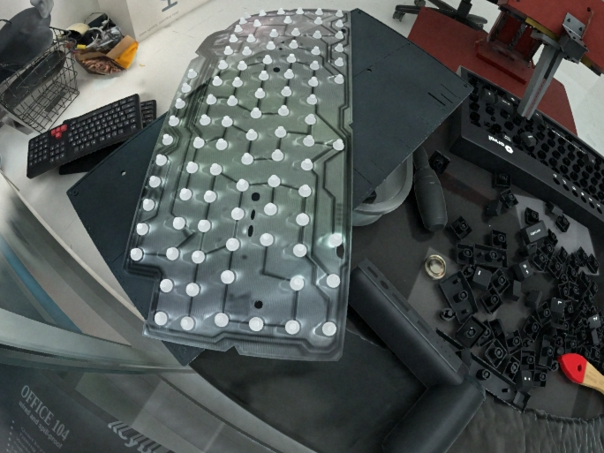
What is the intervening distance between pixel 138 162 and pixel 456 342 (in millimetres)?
261

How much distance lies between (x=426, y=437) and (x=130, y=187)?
24.4 centimetres

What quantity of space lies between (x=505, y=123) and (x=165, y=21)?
126.8cm

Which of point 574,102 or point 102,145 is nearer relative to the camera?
point 102,145

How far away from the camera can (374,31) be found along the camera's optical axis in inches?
10.78

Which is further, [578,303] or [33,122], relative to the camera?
[33,122]

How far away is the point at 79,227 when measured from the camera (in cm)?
66.3

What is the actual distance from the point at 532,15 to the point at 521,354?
330mm

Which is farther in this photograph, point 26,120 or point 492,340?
point 26,120

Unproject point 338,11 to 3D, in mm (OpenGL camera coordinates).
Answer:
(36, 212, -268)

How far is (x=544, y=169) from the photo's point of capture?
0.894 feet

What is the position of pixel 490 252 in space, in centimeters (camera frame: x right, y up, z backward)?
(15.7, -2.2, -23.7)

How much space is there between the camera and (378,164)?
217mm

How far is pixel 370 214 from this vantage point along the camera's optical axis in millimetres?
210

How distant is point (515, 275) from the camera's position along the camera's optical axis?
9.53 inches

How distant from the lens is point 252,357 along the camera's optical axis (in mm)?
195

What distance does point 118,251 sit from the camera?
18.1cm
